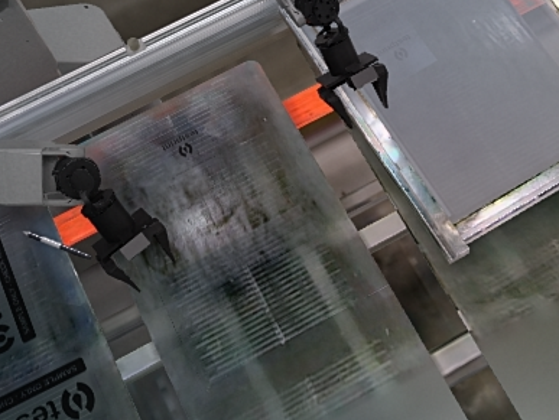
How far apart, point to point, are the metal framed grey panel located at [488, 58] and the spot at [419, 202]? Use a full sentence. The distance separating the metal framed grey panel located at [488, 58] and the spot at [419, 202] is roughly 0.32 m.
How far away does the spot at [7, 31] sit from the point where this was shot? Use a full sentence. The photo places the spot at [7, 31] at a depth of 1.79 m.
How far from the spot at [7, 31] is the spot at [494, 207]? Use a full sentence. The spot at [494, 207] and the spot at [7, 31] sit about 0.93 m from each other.
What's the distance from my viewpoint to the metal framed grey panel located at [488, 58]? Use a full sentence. The z-distance from the camera to the metal framed grey panel located at [488, 58] is 1.78 m.
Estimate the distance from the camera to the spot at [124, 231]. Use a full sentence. The range from the camera to the spot at [124, 231] is 1.54 m.
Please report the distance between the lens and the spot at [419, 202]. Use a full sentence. The spot at [419, 202] appears at a camera distance of 1.68 m.
